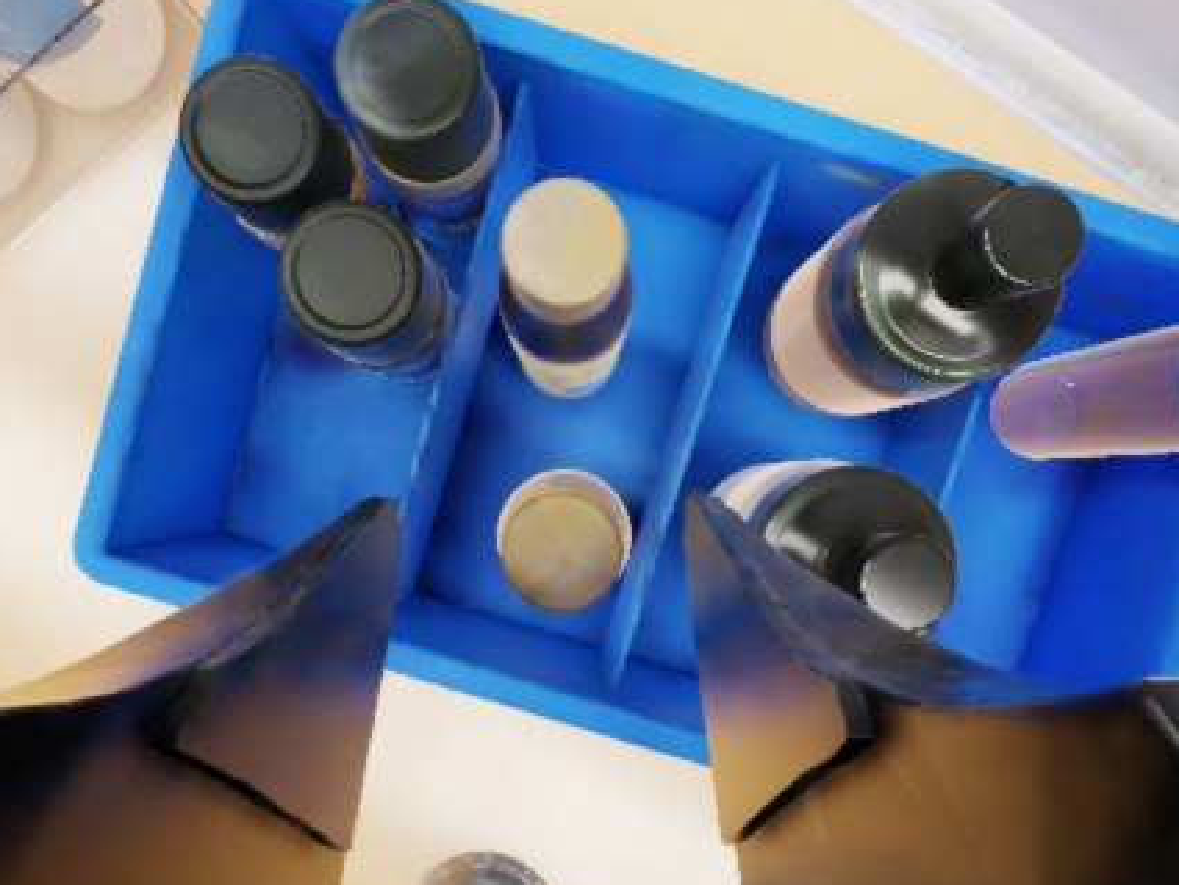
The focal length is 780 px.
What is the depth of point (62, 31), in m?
0.250
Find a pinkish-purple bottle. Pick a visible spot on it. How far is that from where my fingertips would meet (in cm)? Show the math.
Where the fingertips would meet: pixel (553, 489), depth ~ 14.2 cm
Pinkish-purple bottle: pixel (1147, 375), depth ~ 22.4 cm
Ahead = object depth - fingertip depth = 22.4 - 14.2 = 8.2 cm
Right of the fingertips ~ 16.9 cm
Down from the fingertips ~ -3.8 cm
Total distance = sqrt(ahead**2 + right**2 + down**2) = sqrt(8.2**2 + 16.9**2 + (-3.8)**2) = 19.2 cm
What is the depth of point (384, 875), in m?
0.335
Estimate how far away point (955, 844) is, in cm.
5.4
